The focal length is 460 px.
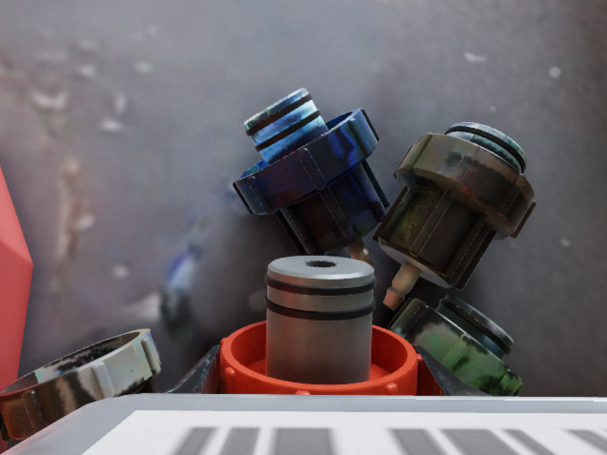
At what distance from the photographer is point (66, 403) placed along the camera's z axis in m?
0.132

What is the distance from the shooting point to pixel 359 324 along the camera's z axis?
0.133m

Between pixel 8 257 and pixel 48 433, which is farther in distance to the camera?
pixel 8 257

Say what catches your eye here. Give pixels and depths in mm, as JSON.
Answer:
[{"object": "dark blue adapter cap", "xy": [339, 195], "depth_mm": 171}, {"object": "brown adapter cap", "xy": [476, 160], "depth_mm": 173}]

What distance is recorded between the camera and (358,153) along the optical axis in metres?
0.163

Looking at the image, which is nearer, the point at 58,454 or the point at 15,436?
the point at 58,454

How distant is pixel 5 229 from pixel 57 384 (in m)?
0.063

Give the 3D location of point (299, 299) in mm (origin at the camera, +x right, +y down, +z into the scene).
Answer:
(-1, 20, 129)

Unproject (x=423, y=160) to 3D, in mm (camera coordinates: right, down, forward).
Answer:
(49, -27, 184)

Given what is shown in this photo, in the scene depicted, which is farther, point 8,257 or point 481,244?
point 481,244

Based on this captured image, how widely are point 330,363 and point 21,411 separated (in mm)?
89

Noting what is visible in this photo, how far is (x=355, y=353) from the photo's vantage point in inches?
5.23

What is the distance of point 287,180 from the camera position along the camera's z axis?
16.0cm

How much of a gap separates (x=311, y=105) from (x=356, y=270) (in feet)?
0.240

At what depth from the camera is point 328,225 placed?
0.174 meters

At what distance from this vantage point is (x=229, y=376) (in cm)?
12.6

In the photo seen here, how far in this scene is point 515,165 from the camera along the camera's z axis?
7.33 inches

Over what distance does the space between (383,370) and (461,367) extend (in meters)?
0.027
